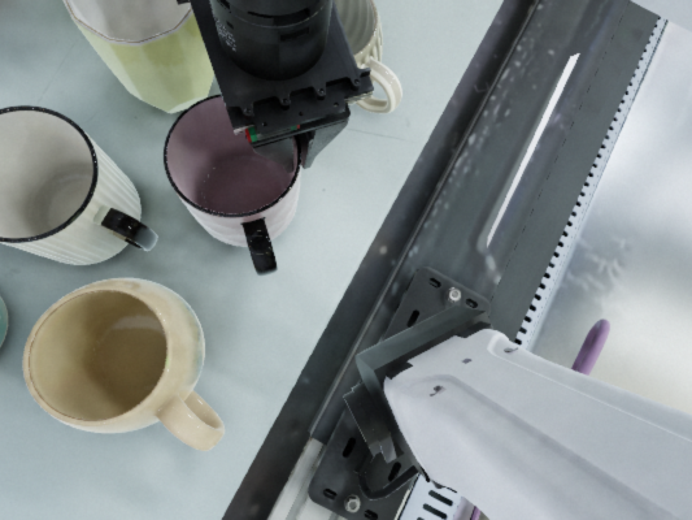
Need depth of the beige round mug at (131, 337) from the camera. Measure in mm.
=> 369 mm.
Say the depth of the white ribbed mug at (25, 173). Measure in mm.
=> 358 mm.
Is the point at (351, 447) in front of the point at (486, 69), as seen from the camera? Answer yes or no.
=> Yes.
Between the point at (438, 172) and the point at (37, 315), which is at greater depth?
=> The point at (438, 172).
